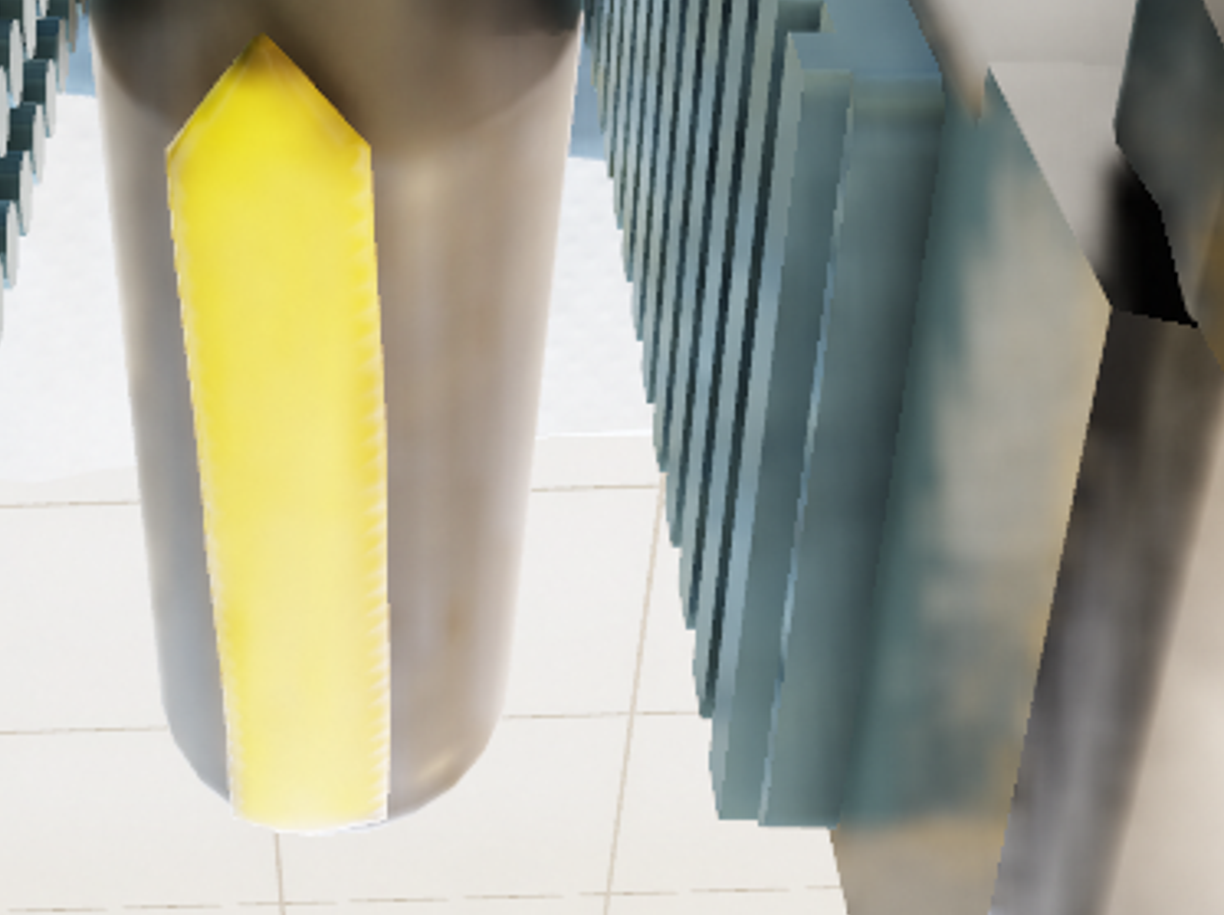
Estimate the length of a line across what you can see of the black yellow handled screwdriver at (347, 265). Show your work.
True size ≈ 2.2 cm
Opposite edges: (115, 265), (554, 265)
Apparent size = 554 − 115 = 439 px
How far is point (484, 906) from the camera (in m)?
1.906
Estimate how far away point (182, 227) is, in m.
0.106
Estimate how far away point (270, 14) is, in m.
0.101
